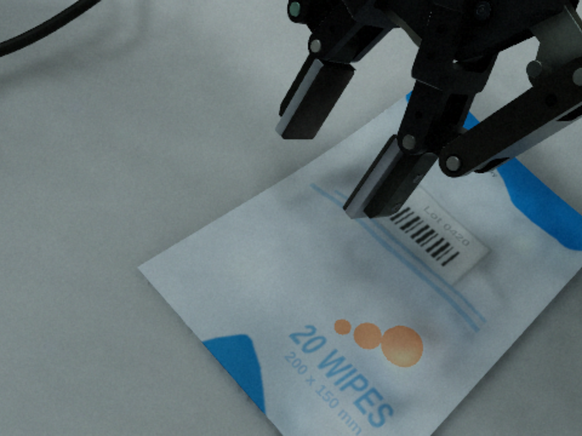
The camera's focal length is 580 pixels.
Which one is more distant from the lens: the point at (511, 131) or the point at (411, 422)?
A. the point at (411, 422) B. the point at (511, 131)
Answer: A. the point at (411, 422)
What's the z-distance of the point at (577, 270) from the camera?
A. 10.0 centimetres B. 20.2 centimetres C. 28.6 centimetres D. 14.2 centimetres
Answer: C. 28.6 centimetres
Is the distance from the camera to the point at (451, 148) smaller than the distance from the camera to the point at (226, 219)?
A. Yes B. No
Answer: A. Yes
When you look at this picture and think about how far things are from the camera, which would you say is nearer, the point at (438, 3) or the point at (494, 323)?
A. the point at (438, 3) B. the point at (494, 323)
Answer: A. the point at (438, 3)
Distance of the point at (451, 148) relative to the point at (438, 3)?
A. 4.8 centimetres B. 2.7 centimetres C. 8.4 centimetres D. 1.6 centimetres
Answer: A. 4.8 centimetres
Compute the norm of the vector from the point at (411, 422) to the point at (226, 219).
A. 12.2 centimetres B. 19.1 centimetres
Answer: A. 12.2 centimetres
